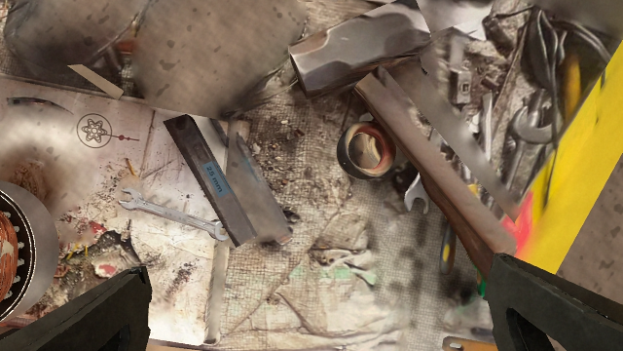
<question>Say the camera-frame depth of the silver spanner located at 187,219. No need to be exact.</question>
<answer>14 inches</answer>
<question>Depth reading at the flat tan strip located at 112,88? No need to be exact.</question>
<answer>15 inches</answer>
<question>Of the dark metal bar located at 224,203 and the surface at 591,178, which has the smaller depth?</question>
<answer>The surface at 591,178</answer>
